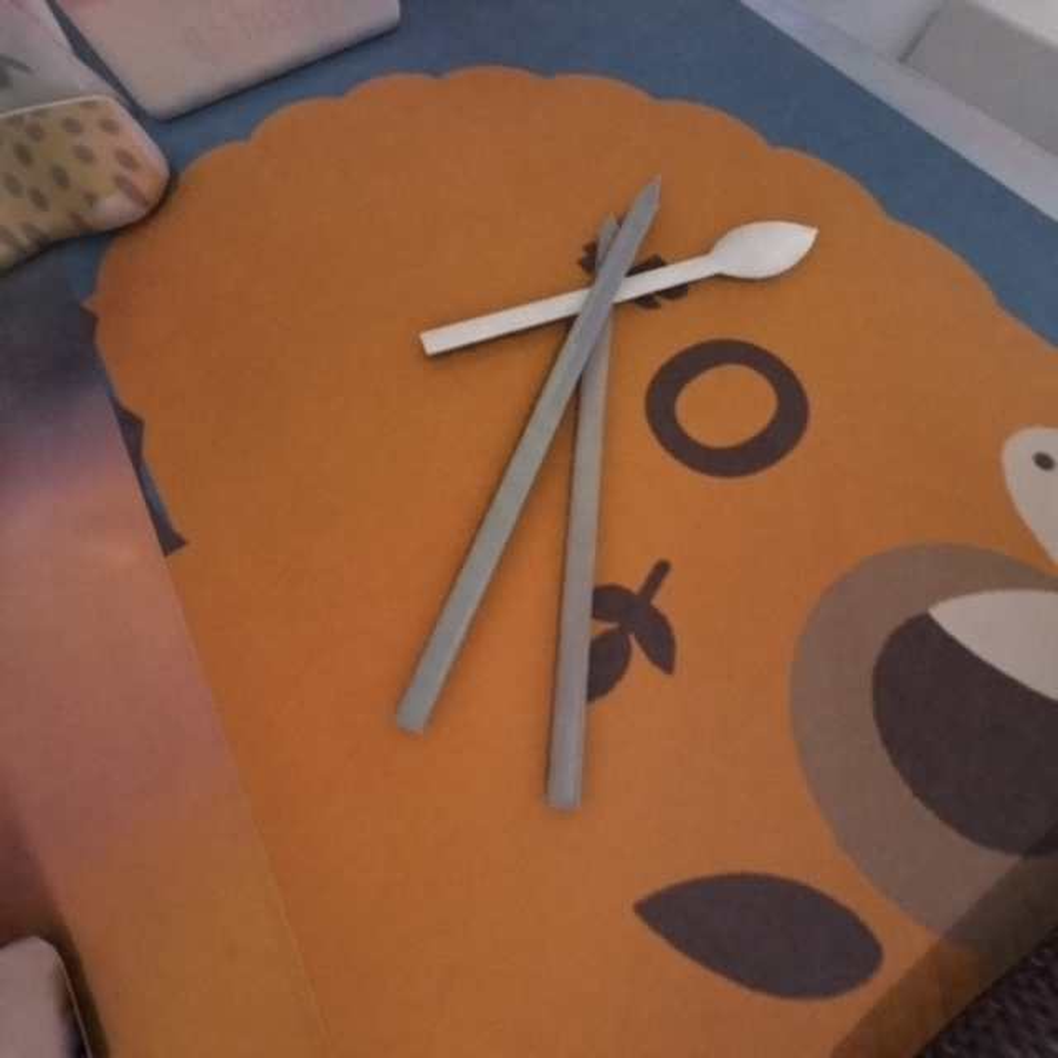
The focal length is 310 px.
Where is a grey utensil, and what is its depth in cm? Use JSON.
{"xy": [428, 662], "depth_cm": 8.5}
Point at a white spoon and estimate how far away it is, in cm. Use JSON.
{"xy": [748, 252], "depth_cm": 11.3}
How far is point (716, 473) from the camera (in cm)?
10.0
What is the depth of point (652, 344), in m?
0.112
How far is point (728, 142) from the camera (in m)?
0.135
